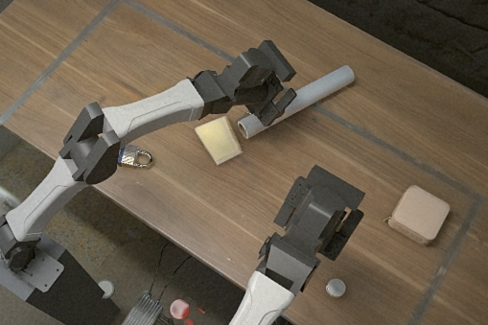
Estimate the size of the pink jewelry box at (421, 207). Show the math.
True size ~ 10.8 cm
Edge pixels: (405, 235), (430, 193)
Apparent size = sqrt((430 - 405)**2 + (235 - 193)**2) = 49 px
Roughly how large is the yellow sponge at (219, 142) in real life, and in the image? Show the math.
True size ~ 10.5 cm
Edge pixels: (210, 121), (227, 160)
Apparent size = sqrt((227 - 210)**2 + (160 - 121)**2) = 43 px
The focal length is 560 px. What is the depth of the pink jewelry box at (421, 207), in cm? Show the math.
Depth = focal length * true size / apparent size = 560 * 10.8 / 49 = 123.4 cm
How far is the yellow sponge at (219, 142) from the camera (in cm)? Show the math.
Depth = focal length * true size / apparent size = 560 * 10.5 / 43 = 136.7 cm
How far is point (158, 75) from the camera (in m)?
1.41
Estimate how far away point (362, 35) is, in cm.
146.0
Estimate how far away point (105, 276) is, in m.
2.11
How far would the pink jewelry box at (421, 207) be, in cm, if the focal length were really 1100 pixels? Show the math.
Depth = focal length * true size / apparent size = 1100 * 10.8 / 49 = 242.4 cm
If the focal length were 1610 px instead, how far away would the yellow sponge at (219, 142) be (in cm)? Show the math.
Depth = focal length * true size / apparent size = 1610 * 10.5 / 43 = 393.1 cm
